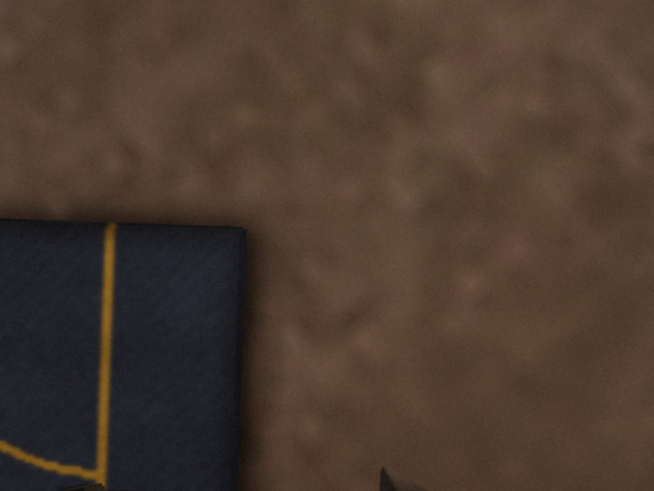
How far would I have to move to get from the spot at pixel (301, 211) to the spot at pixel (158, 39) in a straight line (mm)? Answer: Approximately 51 mm
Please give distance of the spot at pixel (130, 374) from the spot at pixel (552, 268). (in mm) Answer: Approximately 95 mm
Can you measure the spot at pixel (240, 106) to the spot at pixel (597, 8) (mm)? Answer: Approximately 81 mm
